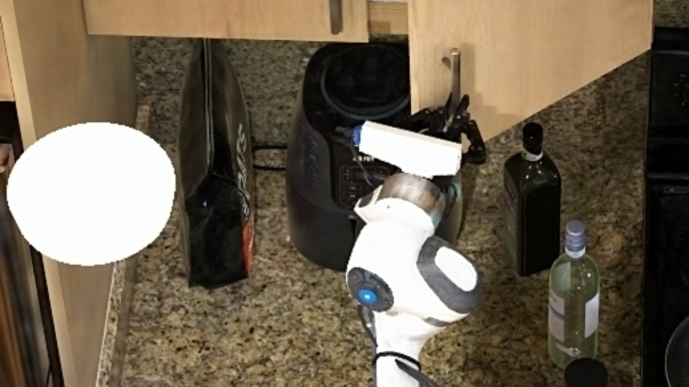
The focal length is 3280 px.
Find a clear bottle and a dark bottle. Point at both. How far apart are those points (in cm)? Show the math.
Clear bottle: pixel (571, 301), depth ~ 490.1 cm
Dark bottle: pixel (523, 188), depth ~ 499.1 cm
Difference in the image plane ~ 18.2 cm
Depth difference = 499.1 - 490.1 = 9.0 cm
Total distance = sqrt(difference in the image plane**2 + depth difference**2) = sqrt(18.2**2 + 9.0**2) = 20.3 cm
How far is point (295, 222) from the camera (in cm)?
511.4
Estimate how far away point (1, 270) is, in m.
4.396
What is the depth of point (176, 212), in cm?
525.6
